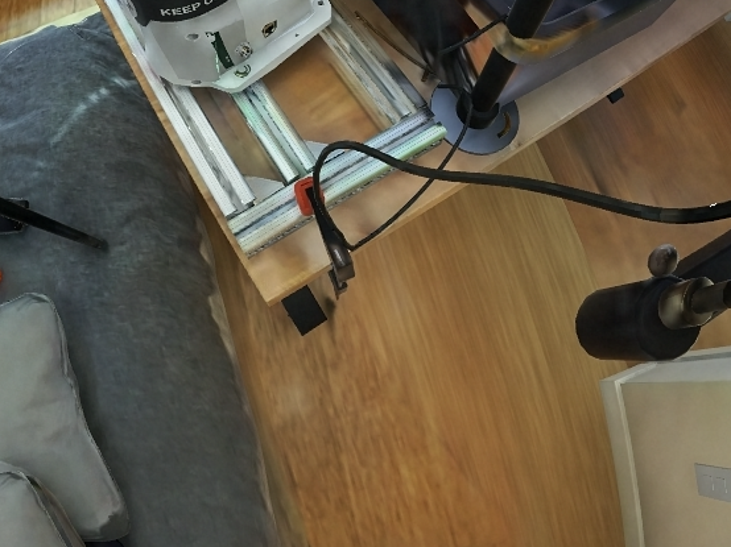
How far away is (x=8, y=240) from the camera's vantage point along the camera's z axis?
2.440 feet

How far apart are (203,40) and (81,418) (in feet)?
1.742

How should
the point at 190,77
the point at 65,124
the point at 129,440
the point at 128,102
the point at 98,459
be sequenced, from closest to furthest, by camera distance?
the point at 190,77 < the point at 98,459 < the point at 129,440 < the point at 65,124 < the point at 128,102

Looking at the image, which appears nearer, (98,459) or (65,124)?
(98,459)

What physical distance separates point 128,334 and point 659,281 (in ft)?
2.700

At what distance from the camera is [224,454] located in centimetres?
85.6

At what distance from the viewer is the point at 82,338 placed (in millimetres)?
736

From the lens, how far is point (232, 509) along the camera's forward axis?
0.818 m

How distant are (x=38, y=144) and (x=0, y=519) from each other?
64.8 centimetres

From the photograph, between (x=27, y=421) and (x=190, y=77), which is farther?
(x=27, y=421)

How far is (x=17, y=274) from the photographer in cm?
74.4

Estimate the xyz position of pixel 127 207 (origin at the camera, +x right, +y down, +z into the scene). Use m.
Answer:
(-0.425, -0.115, 0.856)

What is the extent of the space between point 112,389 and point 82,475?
164mm

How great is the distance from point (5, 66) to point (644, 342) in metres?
1.157

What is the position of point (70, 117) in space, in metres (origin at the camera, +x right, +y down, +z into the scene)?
(-0.538, -0.282, 0.815)

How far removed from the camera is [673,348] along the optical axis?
0.404 ft

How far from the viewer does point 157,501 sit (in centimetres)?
72.9

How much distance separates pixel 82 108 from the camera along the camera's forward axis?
83.6 centimetres

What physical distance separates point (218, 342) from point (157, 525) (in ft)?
1.191

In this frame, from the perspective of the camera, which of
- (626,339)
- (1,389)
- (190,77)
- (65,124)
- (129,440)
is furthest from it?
(65,124)

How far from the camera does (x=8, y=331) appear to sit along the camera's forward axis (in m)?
0.583

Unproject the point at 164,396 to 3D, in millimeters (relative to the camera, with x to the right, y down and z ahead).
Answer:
(-330, 208, 804)

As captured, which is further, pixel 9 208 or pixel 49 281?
pixel 49 281
